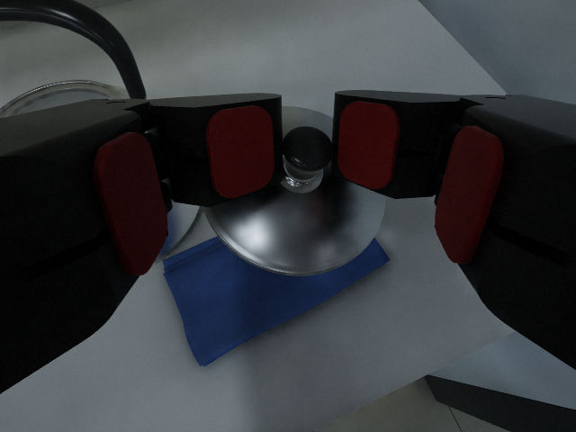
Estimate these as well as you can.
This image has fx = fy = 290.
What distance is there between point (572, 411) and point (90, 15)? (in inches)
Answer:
About 29.4 inches.
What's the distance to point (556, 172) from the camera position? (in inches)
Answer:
About 2.1 inches.
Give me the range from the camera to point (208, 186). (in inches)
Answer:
About 4.4 inches.
